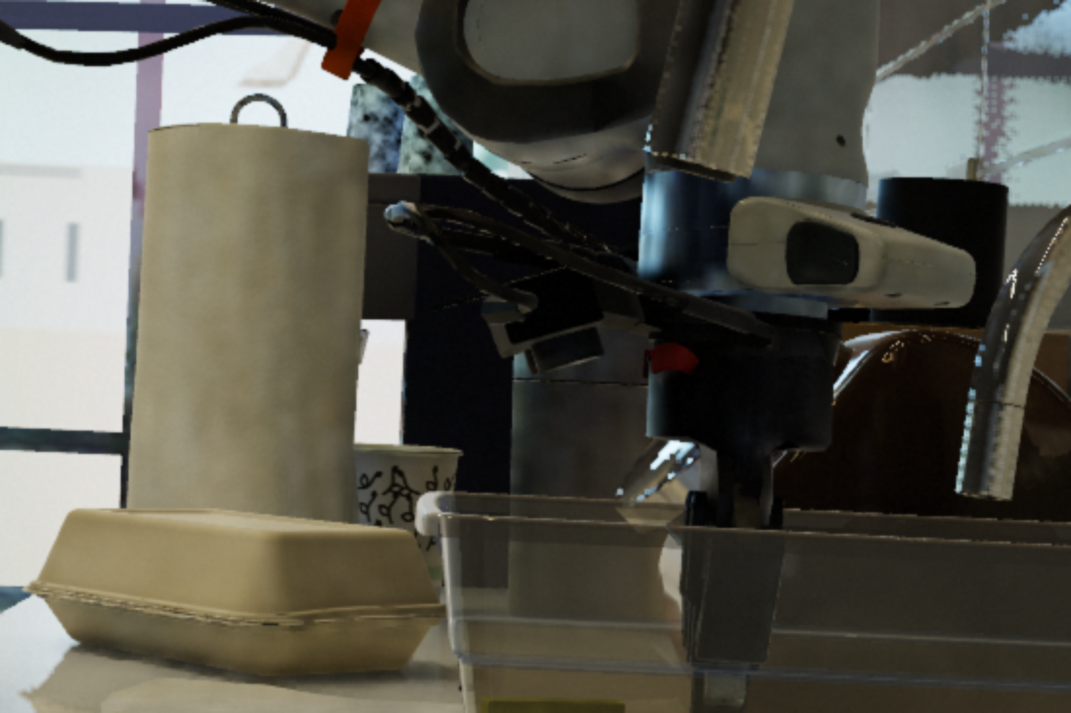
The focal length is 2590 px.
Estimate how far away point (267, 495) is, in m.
1.68
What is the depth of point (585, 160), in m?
1.04
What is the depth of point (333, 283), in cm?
170.0
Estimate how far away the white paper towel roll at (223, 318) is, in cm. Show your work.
Actual size: about 14.9 cm
Edge pixels: (138, 314), (361, 327)
Size in the image = sqrt((361 - 138)^2 + (327 - 314)^2) = 223 px
Distance from the camera = focal length * actual size / size in the image = 2590 * 14.9 / 223 = 173.1 cm
